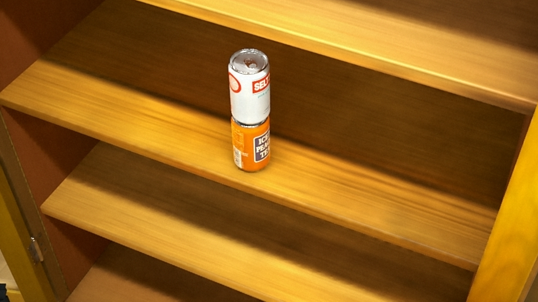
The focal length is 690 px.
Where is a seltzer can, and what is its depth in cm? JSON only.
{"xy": [248, 89], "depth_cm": 96.5}
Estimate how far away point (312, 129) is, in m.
1.17
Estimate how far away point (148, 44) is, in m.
1.31
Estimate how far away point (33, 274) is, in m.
1.45
